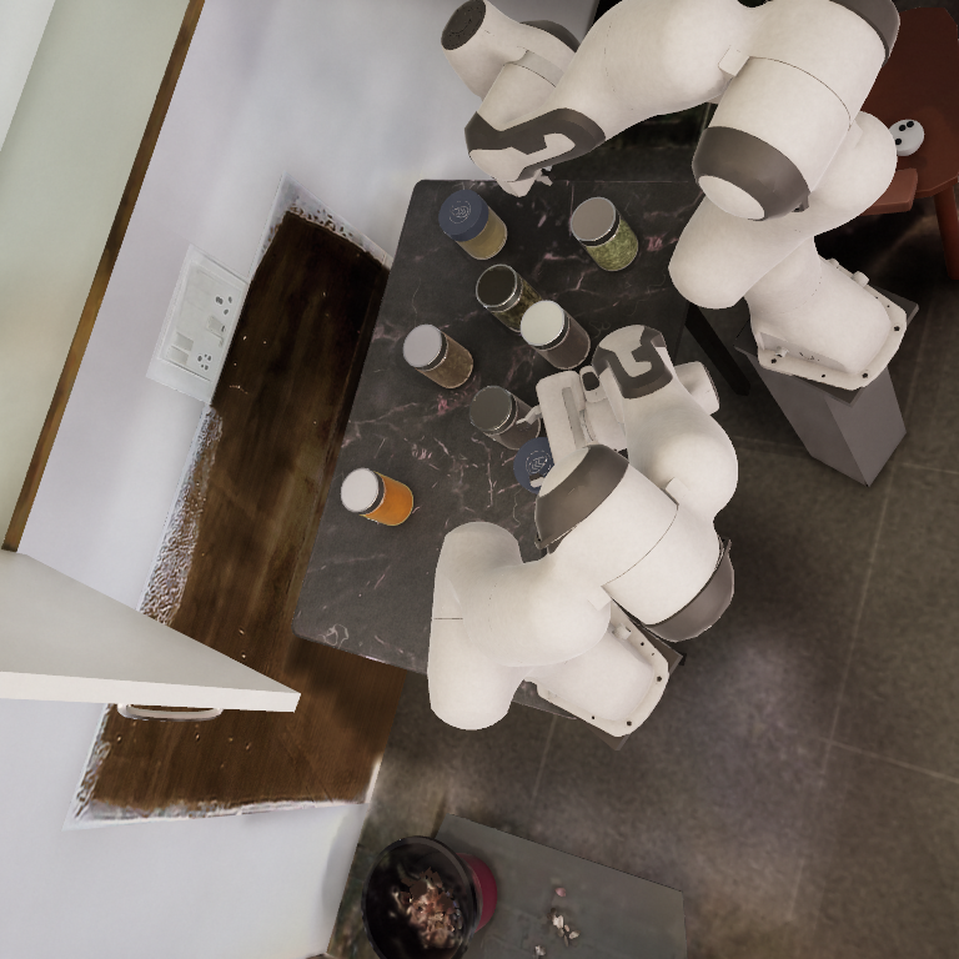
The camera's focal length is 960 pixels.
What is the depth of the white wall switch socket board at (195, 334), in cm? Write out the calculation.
Actual size ~ 24.1 cm
Edge pixels: (178, 390), (219, 262)
Size in the image = sqrt((219 - 178)**2 + (390 - 262)**2) = 134 px
Distance from the camera = focal length * actual size / size in the image = 960 * 24.1 / 134 = 172.7 cm
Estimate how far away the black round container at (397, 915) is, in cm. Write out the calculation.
Actual size ~ 26.9 cm
Edge pixels: (362, 897), (481, 897)
Size in the image = 481 - 362 = 119 px
Distance from the camera = focal length * actual size / size in the image = 960 * 26.9 / 119 = 217.0 cm
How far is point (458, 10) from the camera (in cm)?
114.6
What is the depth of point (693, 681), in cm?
212.3
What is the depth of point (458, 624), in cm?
115.3
